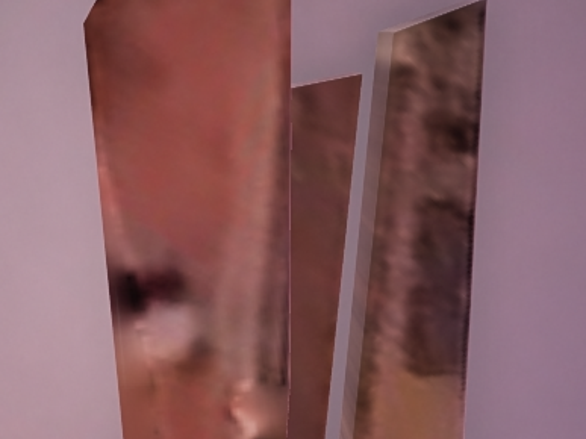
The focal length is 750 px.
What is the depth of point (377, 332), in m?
0.191
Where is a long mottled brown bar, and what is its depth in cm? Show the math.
Position in the image: (405, 147)
Opposite edges: (352, 290), (472, 296)
Size in the image = √((472 - 352)² + (296 - 290)²) = 120 px
Real size ≈ 3.1 cm
Depth = focal length × real size / size in the image = 750 × 3.1 / 120 = 19.4 cm
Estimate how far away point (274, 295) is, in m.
0.159
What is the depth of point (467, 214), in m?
0.184
